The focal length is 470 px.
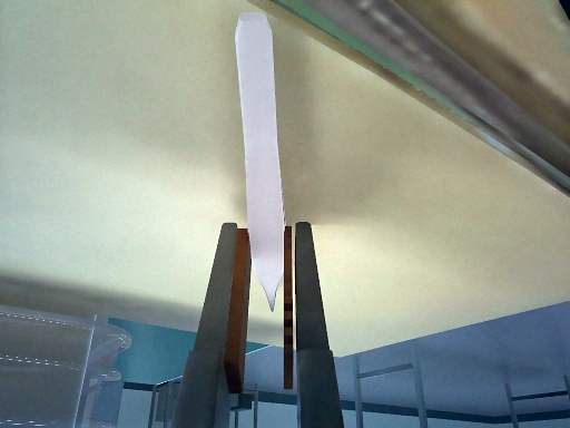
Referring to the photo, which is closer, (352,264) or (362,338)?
(352,264)

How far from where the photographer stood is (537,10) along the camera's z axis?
9.8 centimetres

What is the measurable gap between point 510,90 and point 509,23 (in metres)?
0.02

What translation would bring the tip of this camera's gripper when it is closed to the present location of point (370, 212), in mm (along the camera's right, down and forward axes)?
(28, -9, 3)

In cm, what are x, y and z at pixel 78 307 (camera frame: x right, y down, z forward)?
(-9.0, 4.1, 20.6)

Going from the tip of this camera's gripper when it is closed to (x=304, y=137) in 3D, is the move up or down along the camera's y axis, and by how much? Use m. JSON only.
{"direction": "up", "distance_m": 0.025}

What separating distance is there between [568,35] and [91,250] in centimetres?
14.4

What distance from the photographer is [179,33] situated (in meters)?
0.08

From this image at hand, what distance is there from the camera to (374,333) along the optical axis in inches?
9.58

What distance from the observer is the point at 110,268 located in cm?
16.6

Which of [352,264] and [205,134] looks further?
[352,264]

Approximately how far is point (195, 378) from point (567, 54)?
0.353 ft

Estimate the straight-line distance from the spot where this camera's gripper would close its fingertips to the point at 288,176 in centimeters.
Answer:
2.2

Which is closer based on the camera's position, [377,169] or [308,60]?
[308,60]

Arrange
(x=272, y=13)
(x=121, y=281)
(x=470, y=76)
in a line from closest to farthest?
(x=272, y=13) → (x=470, y=76) → (x=121, y=281)

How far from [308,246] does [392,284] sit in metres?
0.07

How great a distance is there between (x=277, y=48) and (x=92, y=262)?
114 millimetres

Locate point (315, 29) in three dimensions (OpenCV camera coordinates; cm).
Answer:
(0.5, -3.1, 8.0)

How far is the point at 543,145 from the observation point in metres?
0.12

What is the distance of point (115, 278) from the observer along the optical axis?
175mm

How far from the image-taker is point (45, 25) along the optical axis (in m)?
0.08

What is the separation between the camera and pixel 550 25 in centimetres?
10.1

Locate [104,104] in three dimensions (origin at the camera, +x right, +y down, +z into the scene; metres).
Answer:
(-0.035, -0.022, 0.092)

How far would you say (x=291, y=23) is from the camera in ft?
0.25

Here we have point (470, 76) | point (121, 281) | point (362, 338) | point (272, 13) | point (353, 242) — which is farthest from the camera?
point (362, 338)

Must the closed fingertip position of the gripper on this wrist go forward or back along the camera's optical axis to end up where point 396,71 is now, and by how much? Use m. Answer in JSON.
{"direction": "back", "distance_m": 0.037}

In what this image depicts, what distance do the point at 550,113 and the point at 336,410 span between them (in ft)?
0.32
